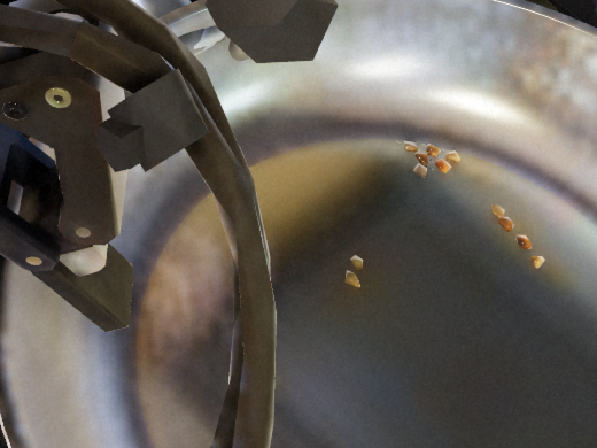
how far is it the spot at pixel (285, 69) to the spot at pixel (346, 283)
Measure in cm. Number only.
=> 8.7
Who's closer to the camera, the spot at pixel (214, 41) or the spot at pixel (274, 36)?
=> spot at pixel (274, 36)
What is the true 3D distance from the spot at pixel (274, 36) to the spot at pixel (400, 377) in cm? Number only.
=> 23.8
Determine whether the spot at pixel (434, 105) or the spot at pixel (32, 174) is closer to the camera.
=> spot at pixel (32, 174)
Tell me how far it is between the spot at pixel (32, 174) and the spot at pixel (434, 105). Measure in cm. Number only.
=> 17.9
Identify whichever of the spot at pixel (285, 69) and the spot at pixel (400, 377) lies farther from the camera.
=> spot at pixel (285, 69)
